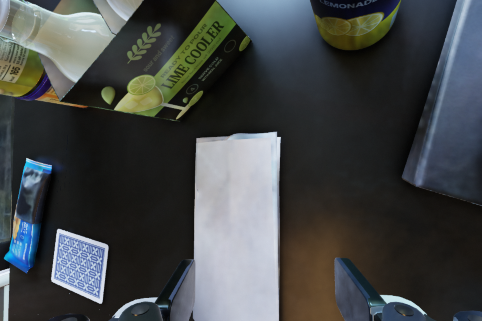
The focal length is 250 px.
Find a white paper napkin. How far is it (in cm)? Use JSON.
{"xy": [247, 163], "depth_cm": 21.1}
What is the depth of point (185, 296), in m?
0.102
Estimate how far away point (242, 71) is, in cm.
23.1
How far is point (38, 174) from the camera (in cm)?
31.6
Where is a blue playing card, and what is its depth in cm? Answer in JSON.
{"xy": [87, 261], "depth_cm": 28.3}
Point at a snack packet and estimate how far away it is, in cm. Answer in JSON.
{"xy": [31, 212], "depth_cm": 30.9}
